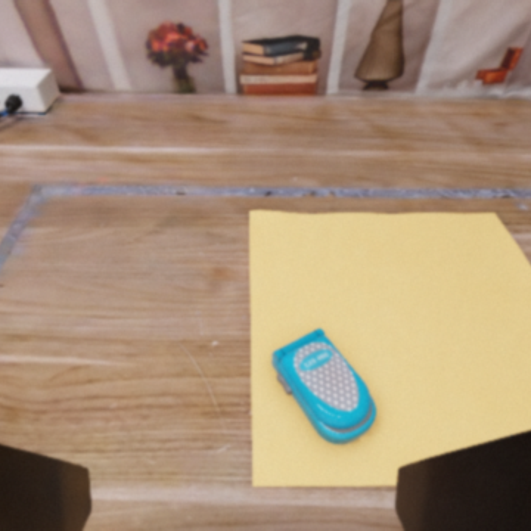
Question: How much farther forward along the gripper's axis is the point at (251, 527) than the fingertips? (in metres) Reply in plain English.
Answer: The forward distance from the fingertips along the gripper's pointing direction to the point at (251, 527) is 0.159 metres.

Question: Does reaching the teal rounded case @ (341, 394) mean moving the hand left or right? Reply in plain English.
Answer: To line up with the teal rounded case @ (341, 394), the gripper must shift right.

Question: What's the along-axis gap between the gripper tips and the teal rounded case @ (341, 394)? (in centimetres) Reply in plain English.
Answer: Along the gripper's pointing direction, the teal rounded case @ (341, 394) lies ahead of the fingertips by 20.6 centimetres.

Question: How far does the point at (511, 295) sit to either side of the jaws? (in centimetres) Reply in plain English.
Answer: Seen from the wrist camera, the point at (511, 295) is offset from the fingertips by 26.9 centimetres to the right.

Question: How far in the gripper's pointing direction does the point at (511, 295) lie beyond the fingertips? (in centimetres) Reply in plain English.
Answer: Looking down the gripper's axis, the fingertips are behind the point at (511, 295) by 31.9 centimetres.

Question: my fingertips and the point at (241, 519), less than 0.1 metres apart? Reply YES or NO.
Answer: NO

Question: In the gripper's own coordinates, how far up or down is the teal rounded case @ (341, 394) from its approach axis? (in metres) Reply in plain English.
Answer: The up/down offset of the teal rounded case @ (341, 394) from the tool axis, in the gripper's frame, is 0.088 metres down.

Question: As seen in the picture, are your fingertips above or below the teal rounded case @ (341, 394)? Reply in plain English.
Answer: The fingertips appear below the teal rounded case @ (341, 394) in the picture.

